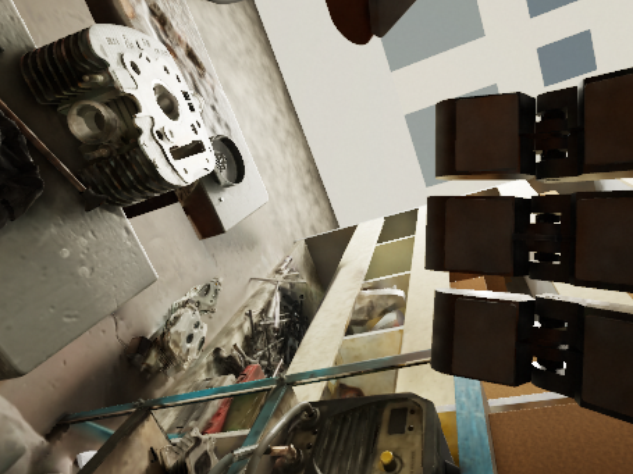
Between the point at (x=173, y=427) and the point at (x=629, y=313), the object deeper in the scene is the point at (x=173, y=427).
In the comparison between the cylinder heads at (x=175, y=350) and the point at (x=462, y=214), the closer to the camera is the point at (x=462, y=214).
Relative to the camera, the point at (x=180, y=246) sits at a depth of 54.6 in.
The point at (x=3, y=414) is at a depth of 33.5 in.
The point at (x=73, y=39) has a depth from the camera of 14.4 in.
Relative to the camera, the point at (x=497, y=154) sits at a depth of 5.0 in.
